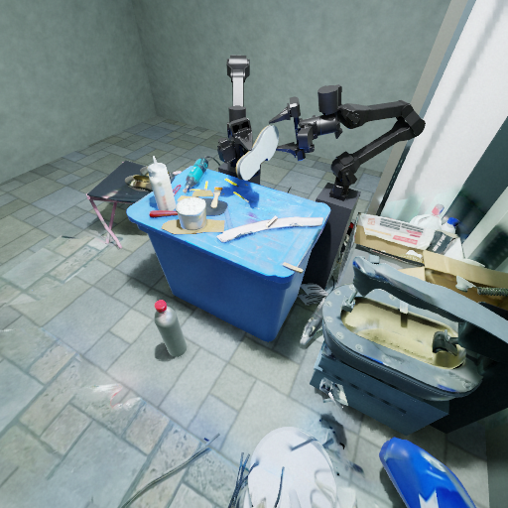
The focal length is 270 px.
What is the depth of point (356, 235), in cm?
139.1
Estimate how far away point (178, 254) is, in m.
1.019
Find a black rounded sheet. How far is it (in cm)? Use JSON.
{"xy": [215, 212], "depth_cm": 96.1}
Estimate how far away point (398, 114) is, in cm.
86.7
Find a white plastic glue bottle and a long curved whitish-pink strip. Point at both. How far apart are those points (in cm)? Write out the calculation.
White plastic glue bottle: at (159, 191), depth ~ 89.6 cm
Long curved whitish-pink strip: at (242, 230), depth ~ 88.7 cm
Offset in the image plane ~ 30.5 cm
Depth offset = 89.6 - 88.7 = 0.9 cm
Total distance = sqrt(offset in the image plane**2 + depth offset**2) = sqrt(30.5**2 + 0.9**2) = 30.5 cm
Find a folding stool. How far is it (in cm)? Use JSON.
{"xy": [115, 194], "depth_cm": 131.7}
